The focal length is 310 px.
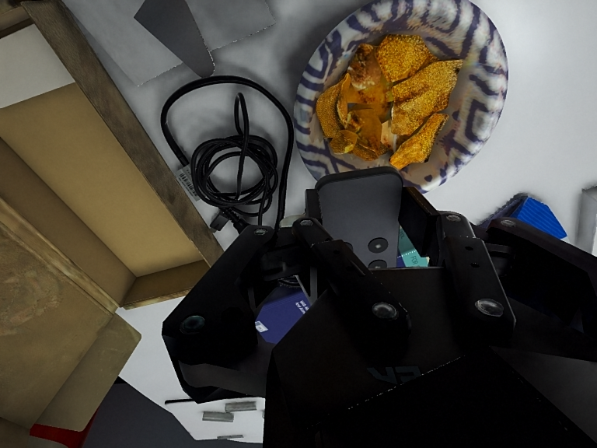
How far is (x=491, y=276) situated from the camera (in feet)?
0.277

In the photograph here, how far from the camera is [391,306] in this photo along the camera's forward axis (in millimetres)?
75

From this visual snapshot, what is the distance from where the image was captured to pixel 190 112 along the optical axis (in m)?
0.254

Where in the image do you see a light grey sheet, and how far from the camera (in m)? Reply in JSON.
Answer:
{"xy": [119, 43], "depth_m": 0.213}

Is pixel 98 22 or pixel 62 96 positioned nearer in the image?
pixel 98 22

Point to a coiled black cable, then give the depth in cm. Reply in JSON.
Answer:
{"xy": [197, 172], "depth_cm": 25.3}

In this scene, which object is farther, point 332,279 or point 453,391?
point 332,279

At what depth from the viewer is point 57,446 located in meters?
0.261

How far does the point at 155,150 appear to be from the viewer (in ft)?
0.877

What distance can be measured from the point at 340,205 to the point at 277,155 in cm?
13.2

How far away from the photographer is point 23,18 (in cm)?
20.4

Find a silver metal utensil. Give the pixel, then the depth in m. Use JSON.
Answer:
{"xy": [176, 15], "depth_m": 0.204}

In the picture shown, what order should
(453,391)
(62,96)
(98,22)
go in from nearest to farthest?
(453,391) → (98,22) → (62,96)

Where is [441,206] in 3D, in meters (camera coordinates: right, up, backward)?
(0.149, 0.018, -0.321)

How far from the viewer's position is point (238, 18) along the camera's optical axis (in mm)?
207

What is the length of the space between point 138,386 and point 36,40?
0.551 metres

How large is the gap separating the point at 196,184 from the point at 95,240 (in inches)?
6.18

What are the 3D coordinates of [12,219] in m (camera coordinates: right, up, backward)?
(-0.239, 0.004, -0.256)

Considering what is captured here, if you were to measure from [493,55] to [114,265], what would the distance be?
394mm

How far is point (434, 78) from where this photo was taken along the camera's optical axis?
22.5 centimetres
